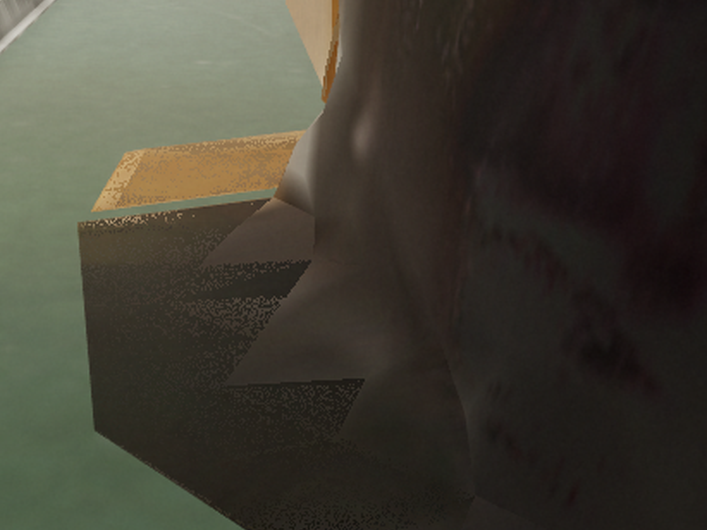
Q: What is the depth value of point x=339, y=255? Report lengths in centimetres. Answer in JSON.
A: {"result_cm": 16.0}
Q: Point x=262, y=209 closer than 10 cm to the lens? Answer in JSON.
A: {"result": false}
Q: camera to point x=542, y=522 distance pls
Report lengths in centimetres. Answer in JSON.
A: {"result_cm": 10.8}
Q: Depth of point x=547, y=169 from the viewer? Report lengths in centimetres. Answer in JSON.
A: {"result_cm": 10.4}
